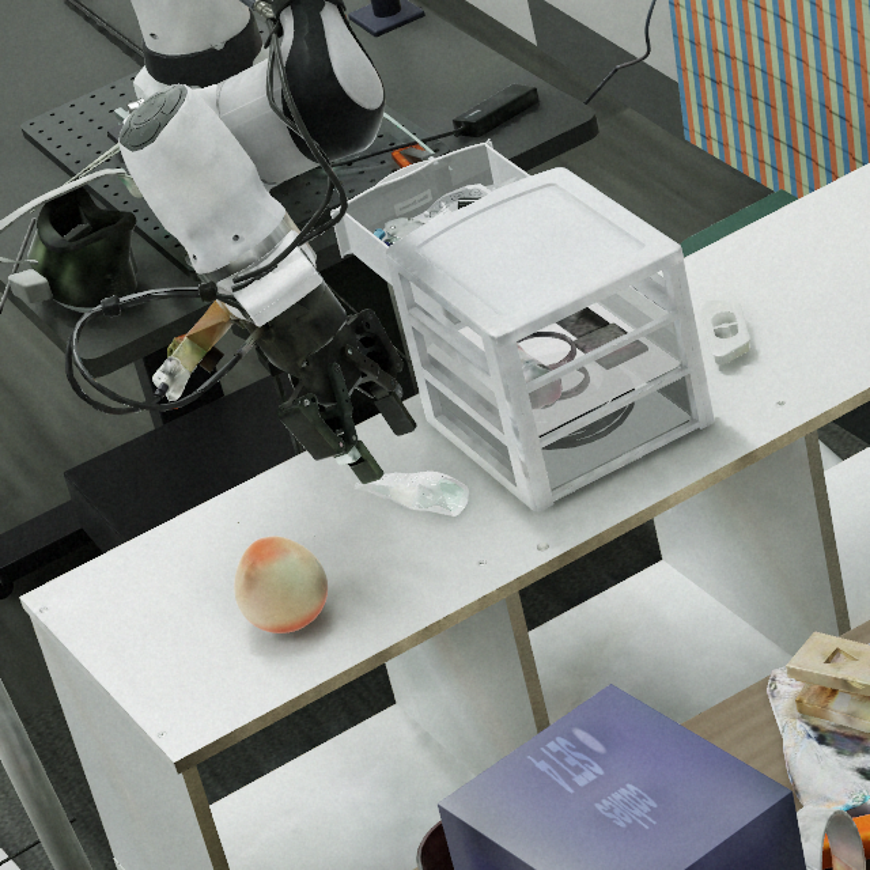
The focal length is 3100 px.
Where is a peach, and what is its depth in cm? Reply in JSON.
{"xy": [286, 602], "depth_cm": 243.8}
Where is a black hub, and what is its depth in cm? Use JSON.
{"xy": [502, 109], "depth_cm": 320.4}
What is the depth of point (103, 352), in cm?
300.7
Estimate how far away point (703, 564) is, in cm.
288.0
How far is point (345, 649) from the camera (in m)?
2.44
